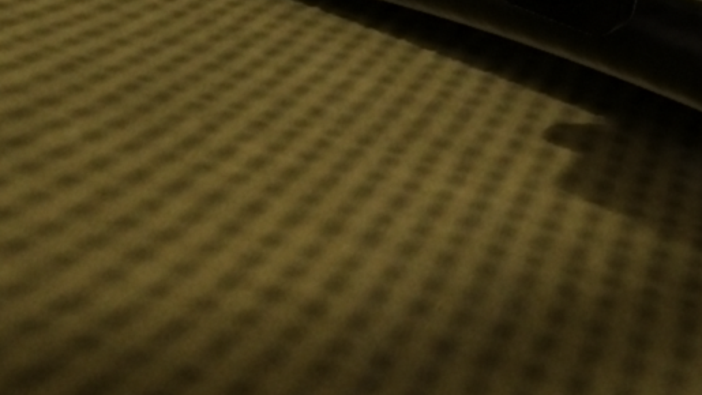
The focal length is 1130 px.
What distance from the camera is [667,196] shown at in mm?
179

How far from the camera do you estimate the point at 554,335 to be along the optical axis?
14.4 centimetres

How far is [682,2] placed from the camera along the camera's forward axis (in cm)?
18.9

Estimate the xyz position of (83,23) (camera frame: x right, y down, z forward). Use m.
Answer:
(-0.048, -0.032, 0.209)

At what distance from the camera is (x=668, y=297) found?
154 mm

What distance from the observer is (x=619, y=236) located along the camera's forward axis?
0.549 feet

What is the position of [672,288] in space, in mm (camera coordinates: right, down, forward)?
(45, 13, 157)

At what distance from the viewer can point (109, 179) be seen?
0.527 ft

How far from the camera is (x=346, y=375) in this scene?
0.429 ft

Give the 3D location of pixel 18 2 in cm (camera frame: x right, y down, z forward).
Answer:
(-6.0, -3.6, 21.1)

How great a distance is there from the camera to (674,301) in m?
0.154

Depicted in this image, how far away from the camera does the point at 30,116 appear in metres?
0.172
